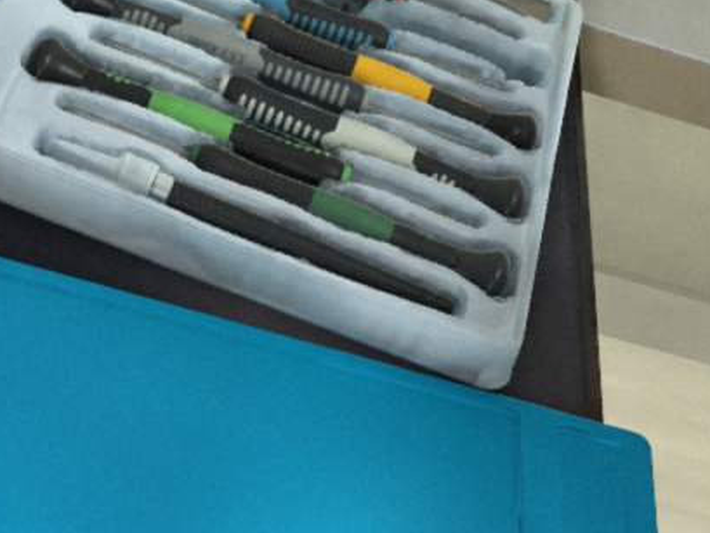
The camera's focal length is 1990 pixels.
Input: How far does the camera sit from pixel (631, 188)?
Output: ~166.9 cm.
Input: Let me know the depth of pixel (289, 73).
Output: ~61.7 cm.
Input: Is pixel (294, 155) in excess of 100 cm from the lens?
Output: No.
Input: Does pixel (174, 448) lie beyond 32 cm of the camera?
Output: Yes.
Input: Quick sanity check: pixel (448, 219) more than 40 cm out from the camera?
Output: Yes.
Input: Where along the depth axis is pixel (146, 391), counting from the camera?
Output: ~52.7 cm.
